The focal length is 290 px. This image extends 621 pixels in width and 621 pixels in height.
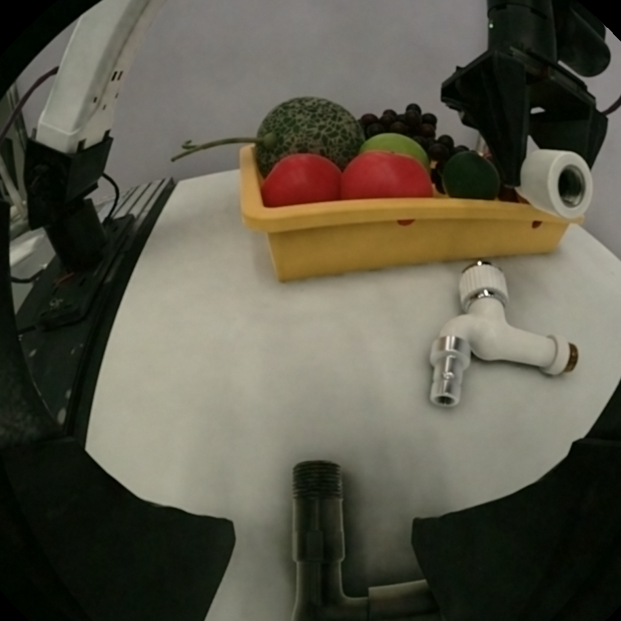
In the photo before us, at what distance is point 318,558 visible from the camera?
2.87 inches

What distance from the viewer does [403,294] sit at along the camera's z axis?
0.20m

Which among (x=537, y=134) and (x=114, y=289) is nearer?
(x=537, y=134)

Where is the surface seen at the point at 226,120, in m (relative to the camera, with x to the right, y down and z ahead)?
(-0.160, -0.363, 0.446)

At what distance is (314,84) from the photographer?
43.0 centimetres

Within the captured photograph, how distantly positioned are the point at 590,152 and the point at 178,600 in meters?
0.28

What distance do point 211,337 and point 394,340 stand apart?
0.384 feet

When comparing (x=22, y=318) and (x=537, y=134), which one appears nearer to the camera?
(x=537, y=134)

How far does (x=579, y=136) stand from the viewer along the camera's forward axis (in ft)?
0.33

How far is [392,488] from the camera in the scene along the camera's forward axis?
0.11 meters

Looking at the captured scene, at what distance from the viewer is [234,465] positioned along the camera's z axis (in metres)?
0.12

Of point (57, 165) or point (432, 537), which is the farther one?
point (57, 165)

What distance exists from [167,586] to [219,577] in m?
0.04

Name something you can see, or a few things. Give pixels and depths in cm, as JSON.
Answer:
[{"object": "yellow tray", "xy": [356, 226], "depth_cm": 18.9}, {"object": "white pipe fitting", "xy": [551, 179], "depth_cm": 9.4}, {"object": "white water faucet", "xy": [450, 348], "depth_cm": 13.7}, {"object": "dark metal water faucet", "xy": [318, 485], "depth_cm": 9.4}]

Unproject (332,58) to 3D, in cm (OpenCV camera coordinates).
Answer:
(3.8, -48.2, 39.6)

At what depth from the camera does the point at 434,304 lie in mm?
195

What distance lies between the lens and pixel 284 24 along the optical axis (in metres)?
0.33

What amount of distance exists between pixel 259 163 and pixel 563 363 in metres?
0.31
